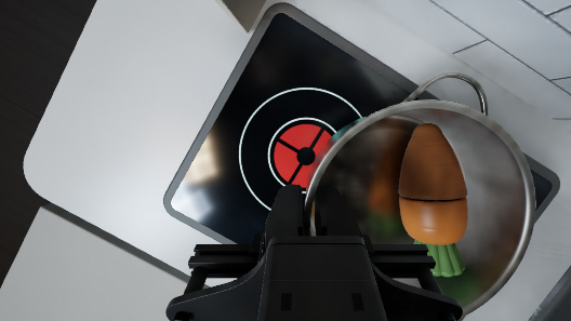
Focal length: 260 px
Prompt: How long would the toy carrot at [441, 168] be if I held it up to a ruler? (in mm) Answer in JSON.
Response: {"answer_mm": 45}

